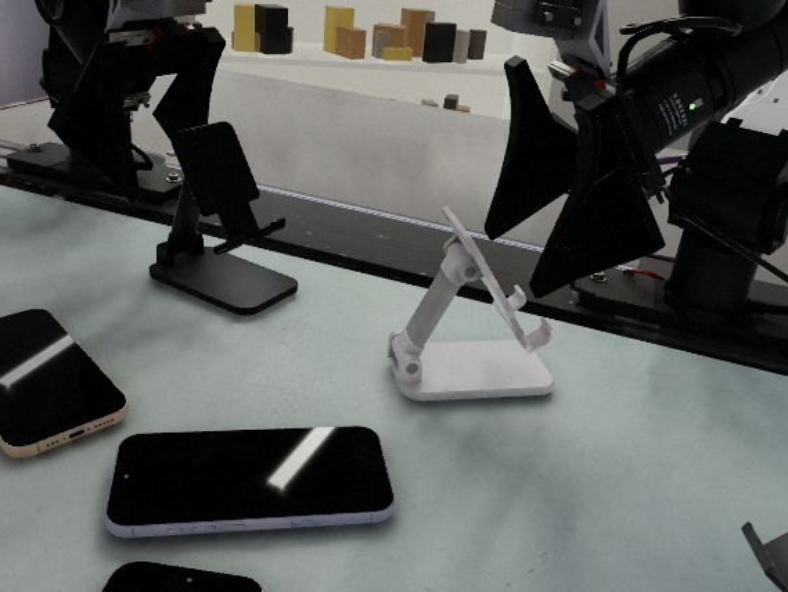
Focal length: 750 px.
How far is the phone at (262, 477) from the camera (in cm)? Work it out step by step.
Actual span ≈ 14.6 cm
Edge pixels: (109, 487), (387, 470)
Apparent span = sqrt((387 - 109)^2 + (487 - 470)^2) = 279 px
Depth = focal length * actual span / apparent span = 750 * 14.6 / 279 = 39.2 cm
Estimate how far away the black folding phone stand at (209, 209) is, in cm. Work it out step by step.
Actual span ≈ 14.2 cm
Edge pixels: (193, 127), (229, 311)
Apparent span = sqrt((229 - 193)^2 + (311 - 127)^2) = 187 px
Depth = focal length * actual span / apparent span = 750 * 14.2 / 187 = 57.0 cm
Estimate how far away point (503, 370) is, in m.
0.525
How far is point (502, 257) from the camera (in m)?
0.717
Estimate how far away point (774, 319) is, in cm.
61.7
